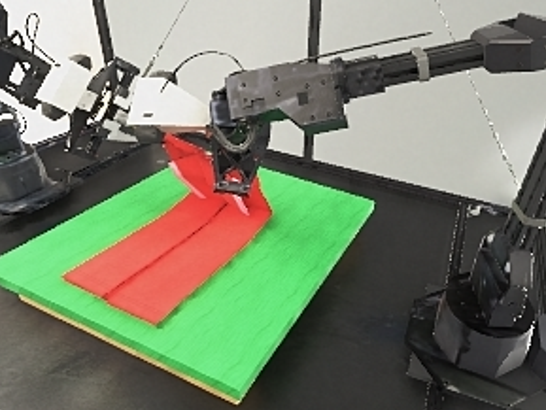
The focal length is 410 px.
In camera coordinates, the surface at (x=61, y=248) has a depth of 707mm.
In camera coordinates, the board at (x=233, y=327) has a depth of 561mm.
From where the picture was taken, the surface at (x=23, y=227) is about 876mm away.
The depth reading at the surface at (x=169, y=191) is 846mm.
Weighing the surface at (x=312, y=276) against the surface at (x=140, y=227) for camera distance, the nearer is the surface at (x=312, y=276).
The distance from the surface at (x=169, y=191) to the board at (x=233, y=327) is 369mm.
